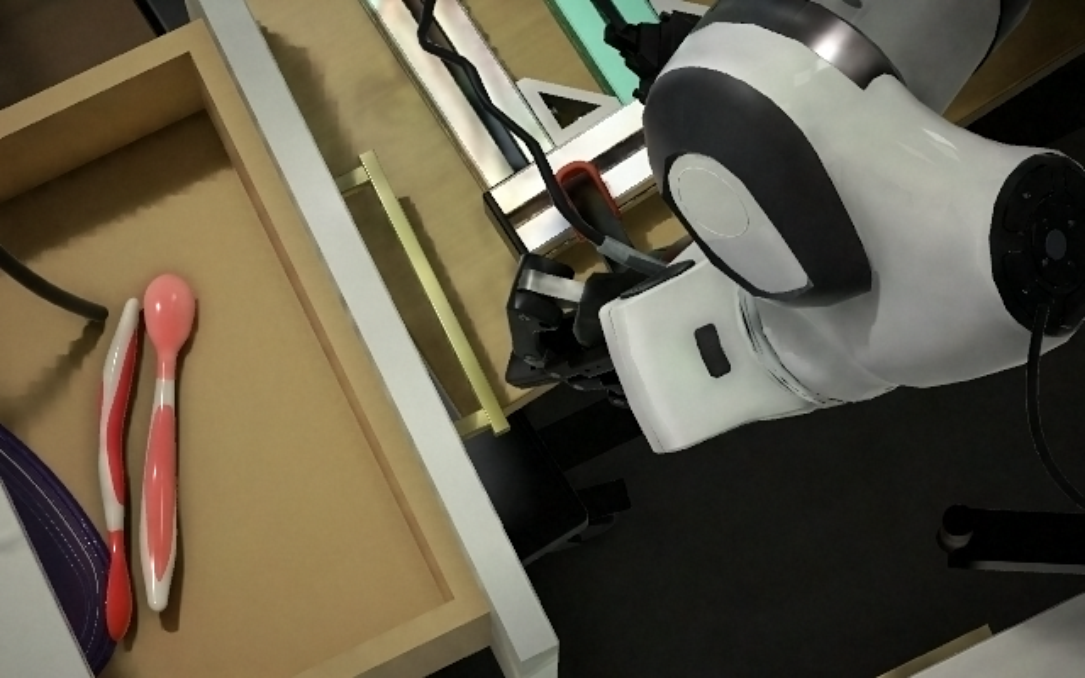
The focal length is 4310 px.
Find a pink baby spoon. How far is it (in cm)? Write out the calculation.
Position in the image: (160, 517)
Opposite edges: (162, 609), (170, 274)
Size in the image = sqrt((170 - 162)^2 + (609 - 274)^2) = 335 px
Real size: about 16.3 cm
Distance = focal length * real size / size in the image = 4310 * 16.3 / 335 = 209.7 cm
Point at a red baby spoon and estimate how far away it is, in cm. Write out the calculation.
Position in the image: (114, 366)
Opposite edges: (112, 638), (119, 322)
Size in the image = sqrt((119 - 112)^2 + (638 - 322)^2) = 316 px
Real size: about 15.3 cm
Distance = focal length * real size / size in the image = 4310 * 15.3 / 316 = 208.7 cm
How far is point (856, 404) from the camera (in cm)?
279.0
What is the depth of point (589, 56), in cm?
206.6
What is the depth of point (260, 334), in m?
2.076
